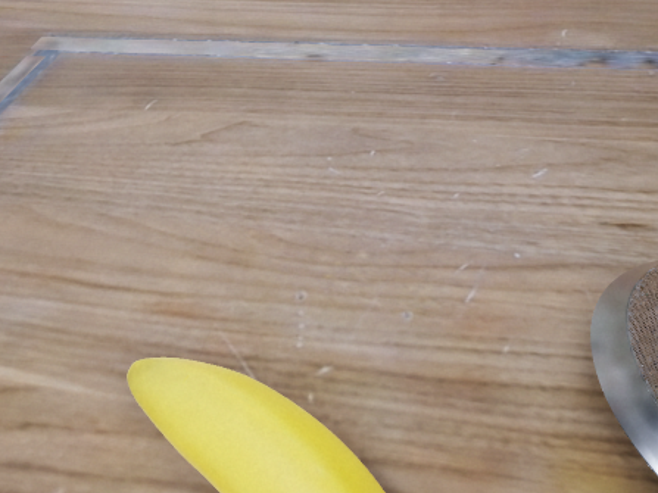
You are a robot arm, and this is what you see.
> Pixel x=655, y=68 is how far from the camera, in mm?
343 millimetres
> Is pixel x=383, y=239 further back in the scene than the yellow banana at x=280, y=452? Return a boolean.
true
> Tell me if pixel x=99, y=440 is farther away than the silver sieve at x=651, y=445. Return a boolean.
true
